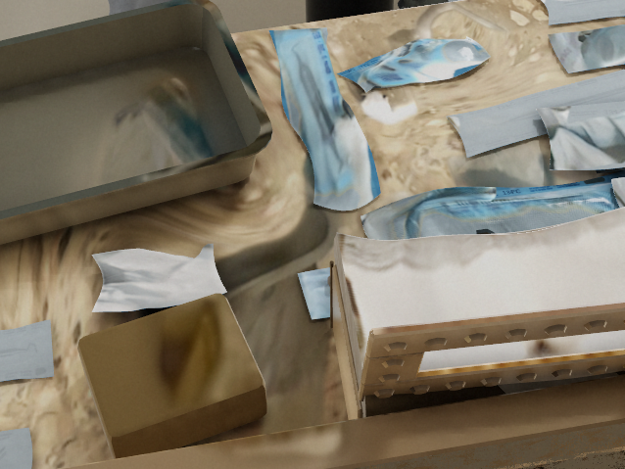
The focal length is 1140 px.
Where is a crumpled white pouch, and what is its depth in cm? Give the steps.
Position in the image: (124, 286)
Endpoints: (102, 281), (218, 274)
Size in the image = √((218 − 102)² + (281 − 274)²) = 116 px
Physical size ≈ 9.2 cm
Distance = focal length × physical size ÷ size in the image = 1140 × 9.2 ÷ 116 = 90.4 cm
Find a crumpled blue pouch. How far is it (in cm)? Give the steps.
Position in the image: (421, 64)
Endpoints: (337, 74), (486, 51)
Size in the image = √((486 − 337)² + (74 − 51)²) = 151 px
Physical size ≈ 14.5 cm
Distance = focal length × physical size ÷ size in the image = 1140 × 14.5 ÷ 151 = 109.5 cm
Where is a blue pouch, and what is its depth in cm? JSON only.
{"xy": [341, 173], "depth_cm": 98.5}
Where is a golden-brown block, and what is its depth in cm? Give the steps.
Position in the image: (164, 356)
Endpoints: (94, 404), (251, 352)
Size in the image = √((251 − 94)² + (404 − 352)²) = 165 px
Physical size ≈ 11.7 cm
Distance = focal length × physical size ÷ size in the image = 1140 × 11.7 ÷ 165 = 80.8 cm
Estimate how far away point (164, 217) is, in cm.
96.9
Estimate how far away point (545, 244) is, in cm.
79.8
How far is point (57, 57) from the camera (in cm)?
107.5
